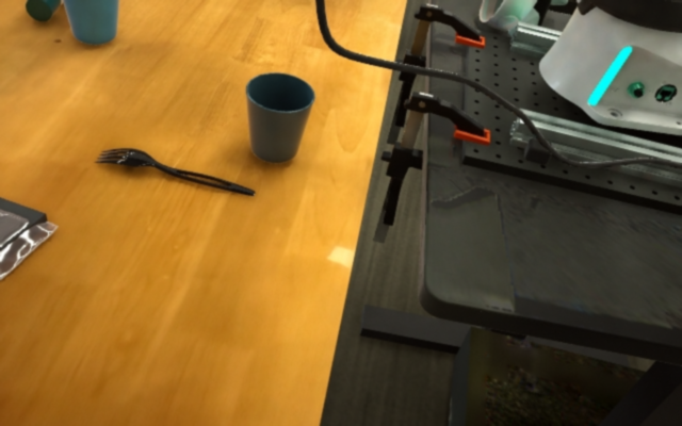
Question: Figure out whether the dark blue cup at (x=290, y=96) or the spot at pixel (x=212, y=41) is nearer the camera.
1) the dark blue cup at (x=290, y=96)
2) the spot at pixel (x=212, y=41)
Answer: 1

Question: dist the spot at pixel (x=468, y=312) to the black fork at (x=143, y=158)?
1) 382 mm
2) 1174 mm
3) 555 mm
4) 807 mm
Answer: 1

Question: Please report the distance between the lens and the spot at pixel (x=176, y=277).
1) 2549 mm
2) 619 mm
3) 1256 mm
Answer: 2

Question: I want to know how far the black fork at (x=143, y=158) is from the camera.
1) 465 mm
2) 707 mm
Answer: 2

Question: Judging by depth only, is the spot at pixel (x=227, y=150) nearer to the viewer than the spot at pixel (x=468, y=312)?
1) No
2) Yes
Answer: 1

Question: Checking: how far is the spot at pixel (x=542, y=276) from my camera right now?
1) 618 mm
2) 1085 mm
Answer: 1

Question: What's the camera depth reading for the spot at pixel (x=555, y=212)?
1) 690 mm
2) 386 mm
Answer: 1

